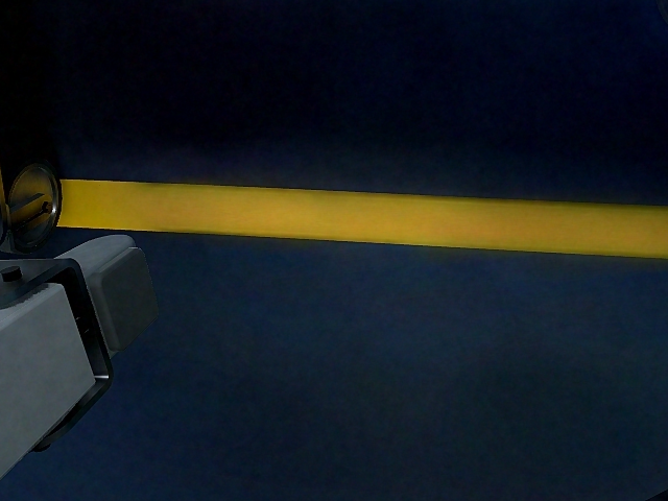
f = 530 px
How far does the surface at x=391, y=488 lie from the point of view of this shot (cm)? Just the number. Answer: 118.5
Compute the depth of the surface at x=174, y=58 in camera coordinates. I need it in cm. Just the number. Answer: 83.1
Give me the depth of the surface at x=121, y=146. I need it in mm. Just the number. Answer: 901
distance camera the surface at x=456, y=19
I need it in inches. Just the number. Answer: 30.3
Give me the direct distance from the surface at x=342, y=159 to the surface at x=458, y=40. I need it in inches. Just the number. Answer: 9.8
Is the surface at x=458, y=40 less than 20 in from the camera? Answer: No
